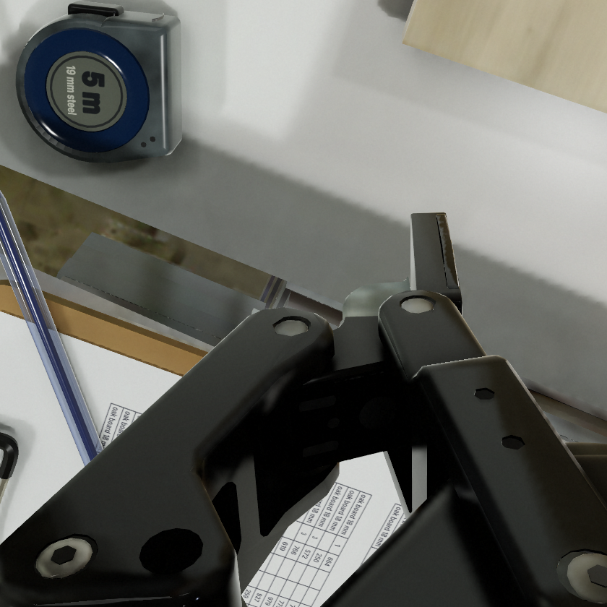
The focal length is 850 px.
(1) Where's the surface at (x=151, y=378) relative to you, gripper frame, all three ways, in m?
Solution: Left by 0.105 meters, down by 0.085 meters, forward by 0.079 meters.
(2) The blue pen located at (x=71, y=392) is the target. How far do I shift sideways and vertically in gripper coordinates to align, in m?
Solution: Left by 0.131 meters, down by 0.086 meters.
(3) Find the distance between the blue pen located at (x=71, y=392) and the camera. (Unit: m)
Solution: Roughly 0.278 meters.
